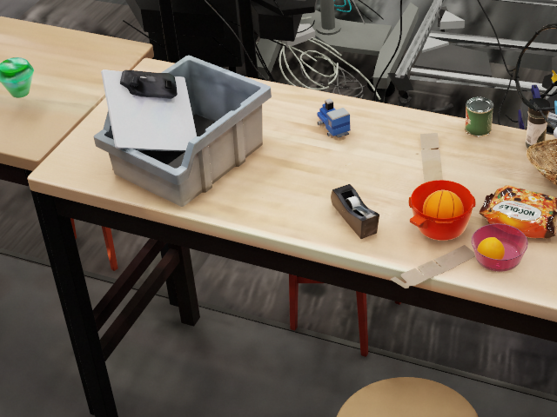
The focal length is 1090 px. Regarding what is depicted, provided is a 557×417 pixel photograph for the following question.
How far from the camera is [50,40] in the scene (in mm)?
3199

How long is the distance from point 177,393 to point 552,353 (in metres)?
1.197

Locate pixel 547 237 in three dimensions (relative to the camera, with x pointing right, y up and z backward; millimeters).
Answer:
(588, -64, -2378)

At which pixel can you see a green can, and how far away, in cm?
(476, 121), 267.0 cm

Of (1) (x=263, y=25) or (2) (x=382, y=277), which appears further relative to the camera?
(1) (x=263, y=25)

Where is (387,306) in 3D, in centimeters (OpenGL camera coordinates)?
(37.0, -33.1, -368.7)

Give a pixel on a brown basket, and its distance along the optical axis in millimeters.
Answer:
(552,176), 2484 millimeters

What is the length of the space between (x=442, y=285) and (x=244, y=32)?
1.811m

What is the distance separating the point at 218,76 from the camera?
2.710 meters

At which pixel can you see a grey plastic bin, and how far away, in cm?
(246, 95), 267.5 cm

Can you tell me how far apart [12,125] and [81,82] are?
246mm

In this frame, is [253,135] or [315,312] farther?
[315,312]

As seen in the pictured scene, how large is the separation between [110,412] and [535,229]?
58.64 inches

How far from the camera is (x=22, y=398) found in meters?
3.484

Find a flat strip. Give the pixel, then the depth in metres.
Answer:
(433,175), 2.591 metres

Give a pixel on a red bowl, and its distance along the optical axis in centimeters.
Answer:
(418,199), 244.9 centimeters

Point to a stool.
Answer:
(360,310)

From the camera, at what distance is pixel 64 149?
9.095 ft

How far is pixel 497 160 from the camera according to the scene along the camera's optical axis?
8.607 ft

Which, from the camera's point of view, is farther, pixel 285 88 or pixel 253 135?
pixel 285 88

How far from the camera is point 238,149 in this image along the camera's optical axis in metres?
2.634

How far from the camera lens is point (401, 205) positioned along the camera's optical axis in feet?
8.250

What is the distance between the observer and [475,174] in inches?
101.85
